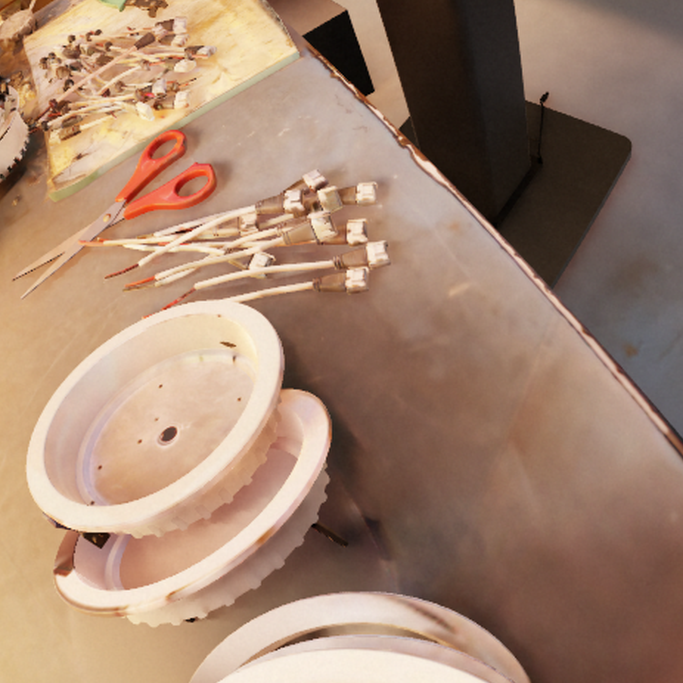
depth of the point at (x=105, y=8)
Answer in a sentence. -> From the look of it, the point at (x=105, y=8) is 615 mm from the camera.
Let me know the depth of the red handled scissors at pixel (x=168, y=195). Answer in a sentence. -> The camera is separated from the red handled scissors at pixel (x=168, y=195) by 442 mm.
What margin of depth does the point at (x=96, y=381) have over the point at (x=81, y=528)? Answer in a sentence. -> How much farther the point at (x=96, y=381) is than the point at (x=81, y=528) from the camera: 91 mm.
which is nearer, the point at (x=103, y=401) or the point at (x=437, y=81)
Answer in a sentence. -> For the point at (x=103, y=401) versus the point at (x=437, y=81), closer to the camera is the point at (x=103, y=401).
